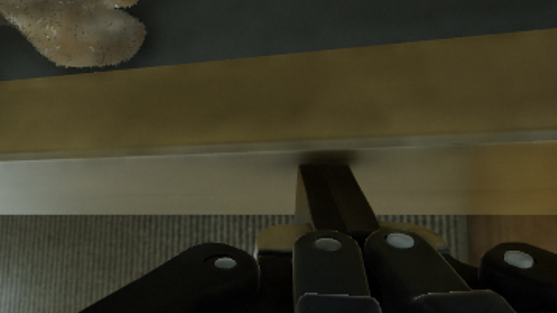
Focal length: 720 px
The camera sees the spot at pixel 10,249 at a depth of 75 centimeters.
The distance of the spot at pixel 290,117 from the spot at pixel 24,253 is about 67 centimeters.
Comparing the spot at pixel 24,253 and the spot at pixel 543,267, the more distant object is the spot at pixel 24,253.
Comparing how far the spot at pixel 35,288 and the spot at pixel 290,117 are from the camera, the farther is the spot at pixel 35,288.
The distance from the camera to the spot at pixel 402,142 is 14 centimeters.
